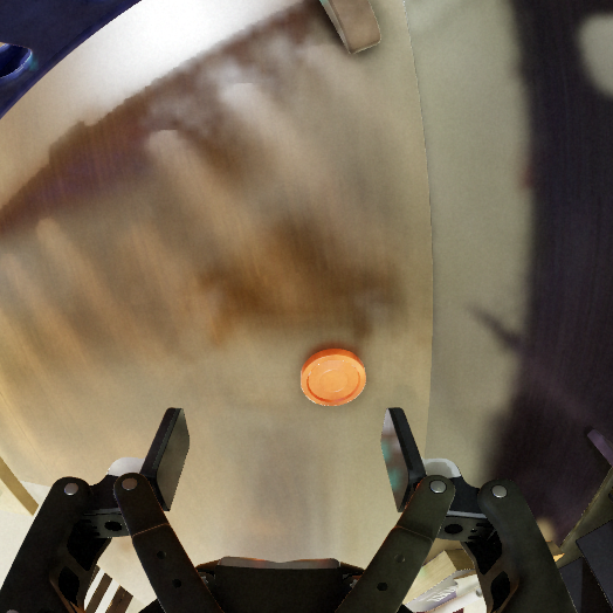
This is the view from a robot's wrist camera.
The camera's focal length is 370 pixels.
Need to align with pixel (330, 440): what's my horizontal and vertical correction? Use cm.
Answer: right 2.3 and down 4.5
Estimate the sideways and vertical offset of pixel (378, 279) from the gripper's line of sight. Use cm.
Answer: right 3.9 and up 5.0
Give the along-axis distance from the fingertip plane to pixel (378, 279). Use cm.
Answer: 2.5
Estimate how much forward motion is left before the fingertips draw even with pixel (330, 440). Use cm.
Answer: 2.7
